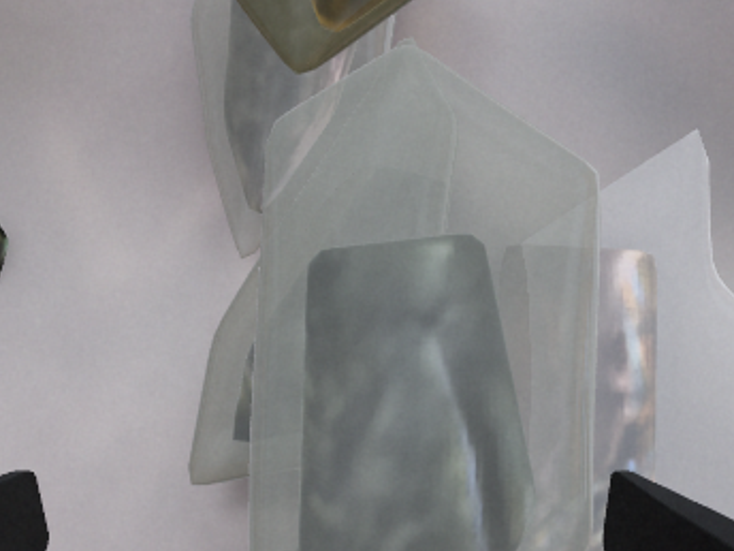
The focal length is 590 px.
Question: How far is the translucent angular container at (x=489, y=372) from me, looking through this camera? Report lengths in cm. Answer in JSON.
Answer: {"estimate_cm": 12.3}

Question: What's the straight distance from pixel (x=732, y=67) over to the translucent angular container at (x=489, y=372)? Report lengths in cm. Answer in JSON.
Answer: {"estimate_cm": 14.9}

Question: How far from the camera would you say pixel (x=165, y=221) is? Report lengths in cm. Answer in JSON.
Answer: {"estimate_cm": 19.3}

